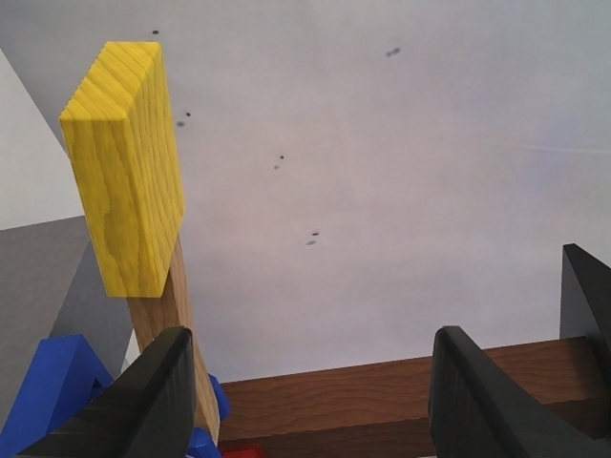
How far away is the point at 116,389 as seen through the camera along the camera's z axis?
0.111 meters

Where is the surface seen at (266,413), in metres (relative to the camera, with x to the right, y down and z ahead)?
(-0.017, 0.079, 0.273)

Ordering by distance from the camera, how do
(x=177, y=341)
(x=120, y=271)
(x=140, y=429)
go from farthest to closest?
(x=120, y=271) > (x=177, y=341) > (x=140, y=429)

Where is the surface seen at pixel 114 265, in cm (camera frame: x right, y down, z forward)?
(-4.6, 0.9, 15.3)

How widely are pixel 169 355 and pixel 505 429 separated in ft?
0.207

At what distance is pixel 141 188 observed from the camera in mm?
141

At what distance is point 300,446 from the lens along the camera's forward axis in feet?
0.885

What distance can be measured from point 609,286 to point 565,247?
2.8 cm

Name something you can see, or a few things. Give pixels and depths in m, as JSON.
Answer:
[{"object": "lever", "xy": [130, 218], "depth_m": 0.144}]

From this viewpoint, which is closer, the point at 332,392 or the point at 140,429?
the point at 140,429

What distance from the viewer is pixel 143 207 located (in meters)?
0.143

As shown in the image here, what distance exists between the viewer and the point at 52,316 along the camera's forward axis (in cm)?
25.0

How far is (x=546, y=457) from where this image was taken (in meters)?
0.090

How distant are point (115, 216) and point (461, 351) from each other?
80 mm

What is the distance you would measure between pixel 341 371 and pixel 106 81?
18.0 centimetres

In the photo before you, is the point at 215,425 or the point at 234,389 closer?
the point at 215,425

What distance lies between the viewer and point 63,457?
0.091m

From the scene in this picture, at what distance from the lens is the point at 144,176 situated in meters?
0.143
